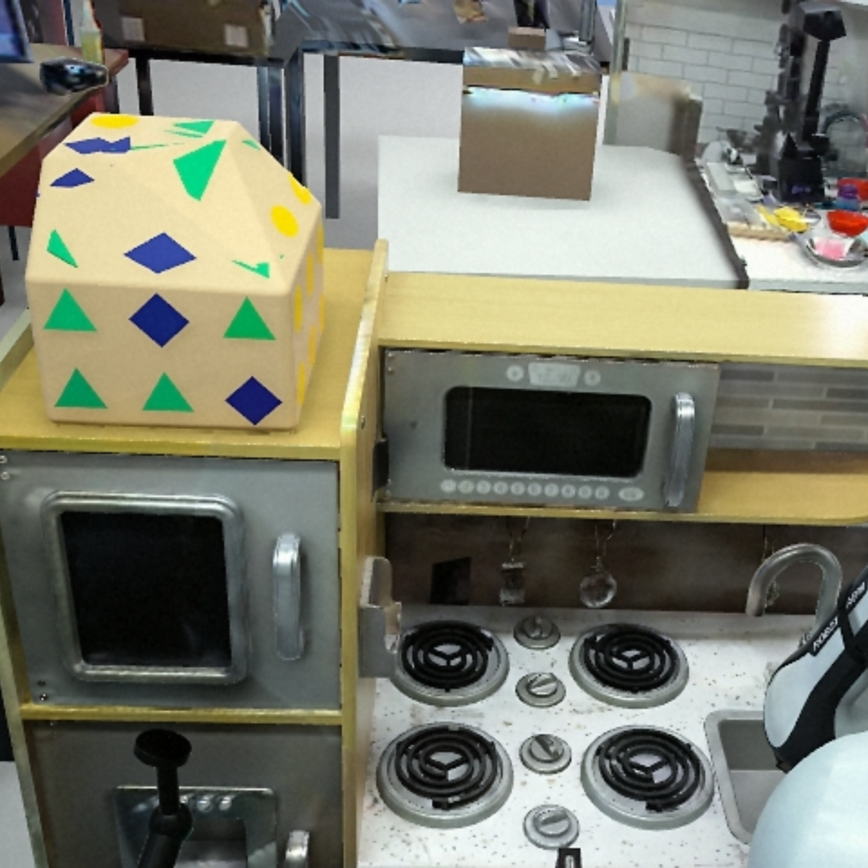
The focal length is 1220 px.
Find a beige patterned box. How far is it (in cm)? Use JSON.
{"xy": [212, 311], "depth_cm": 83.4}
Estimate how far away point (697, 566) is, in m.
1.431
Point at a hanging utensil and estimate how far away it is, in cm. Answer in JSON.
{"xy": [604, 590], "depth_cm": 136.9}
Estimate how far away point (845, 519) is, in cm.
121.8
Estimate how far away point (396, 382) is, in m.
1.113
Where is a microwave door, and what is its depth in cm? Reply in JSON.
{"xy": [452, 395], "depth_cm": 113.3}
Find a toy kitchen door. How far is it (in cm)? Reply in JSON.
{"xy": [178, 565], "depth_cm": 92.6}
